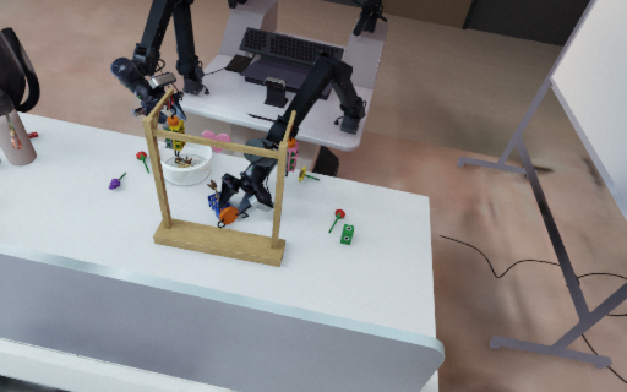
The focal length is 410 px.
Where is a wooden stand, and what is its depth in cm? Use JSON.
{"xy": [173, 230], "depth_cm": 105.0}
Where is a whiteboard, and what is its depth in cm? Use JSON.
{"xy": [604, 52], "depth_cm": 176.5}
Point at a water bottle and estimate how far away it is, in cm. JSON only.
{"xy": [14, 137], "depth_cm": 109.7}
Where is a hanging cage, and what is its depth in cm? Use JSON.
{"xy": [172, 124], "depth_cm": 94.9}
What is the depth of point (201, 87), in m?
1.537
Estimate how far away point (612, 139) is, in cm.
161.0
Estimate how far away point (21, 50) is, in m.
1.759
